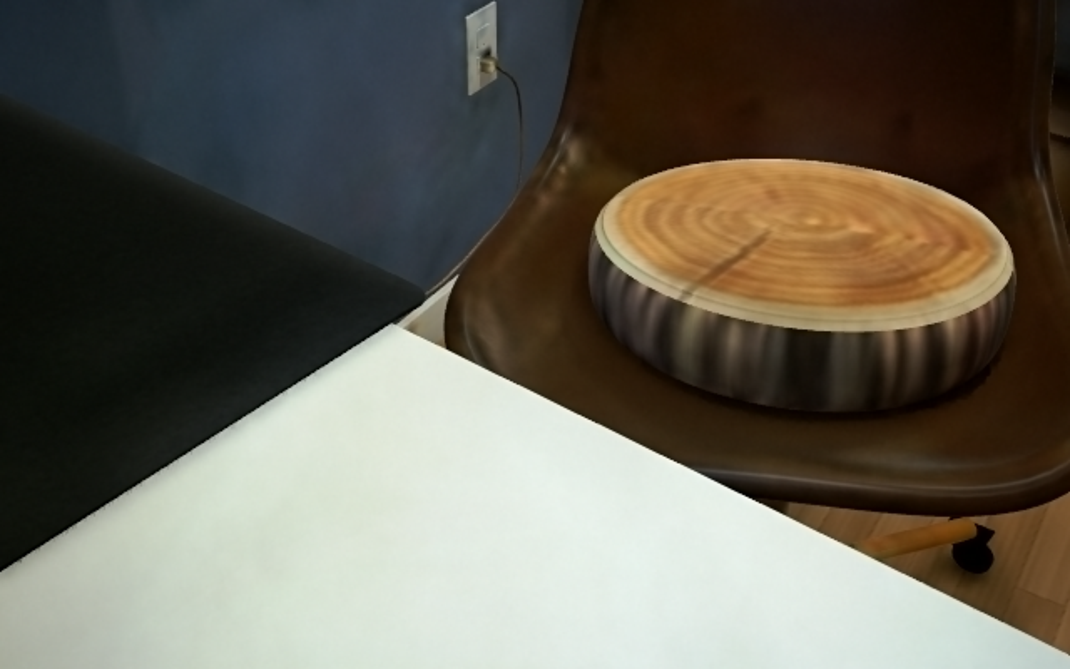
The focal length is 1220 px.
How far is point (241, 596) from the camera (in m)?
0.42
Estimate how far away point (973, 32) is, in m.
1.13
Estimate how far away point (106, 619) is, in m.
0.41
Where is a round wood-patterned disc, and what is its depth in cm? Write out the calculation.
Pixel: (912, 271)
Edge pixels: (588, 261), (1012, 308)
Apparent span = sqrt((1012 - 588)**2 + (308 - 261)**2) = 427 px
Actual span ~ 33.2 cm
Distance = focal length * actual span / apparent span = 1220 * 33.2 / 427 = 94.9 cm
